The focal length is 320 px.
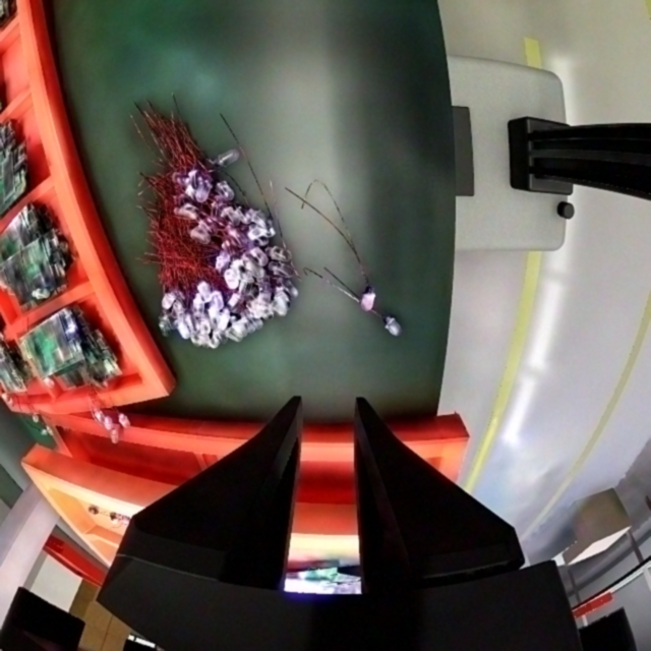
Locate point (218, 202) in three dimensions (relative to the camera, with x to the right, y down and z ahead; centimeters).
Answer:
(-5.5, -6.3, 14.8)

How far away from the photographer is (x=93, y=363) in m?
0.191

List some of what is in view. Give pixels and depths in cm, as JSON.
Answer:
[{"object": "board", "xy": [39, 344], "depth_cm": 17.3}]

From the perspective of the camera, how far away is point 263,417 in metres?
0.223

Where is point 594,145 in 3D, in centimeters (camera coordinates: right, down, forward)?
(39.8, -26.6, 29.4)

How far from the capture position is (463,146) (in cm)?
54.4

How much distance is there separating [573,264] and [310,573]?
1.134 m

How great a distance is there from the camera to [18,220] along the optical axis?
13.7cm

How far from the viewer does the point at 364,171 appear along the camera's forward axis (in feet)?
0.472

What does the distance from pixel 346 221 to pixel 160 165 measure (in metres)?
0.107

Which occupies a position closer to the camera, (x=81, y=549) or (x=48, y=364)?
(x=48, y=364)

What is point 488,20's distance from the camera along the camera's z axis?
513 millimetres

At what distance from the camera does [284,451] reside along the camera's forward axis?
0.075m

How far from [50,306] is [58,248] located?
5.0 cm

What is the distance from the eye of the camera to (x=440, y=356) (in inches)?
7.49

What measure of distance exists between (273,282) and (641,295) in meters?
1.502

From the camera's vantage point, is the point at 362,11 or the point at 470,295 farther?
the point at 470,295

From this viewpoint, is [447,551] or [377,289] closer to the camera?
[447,551]
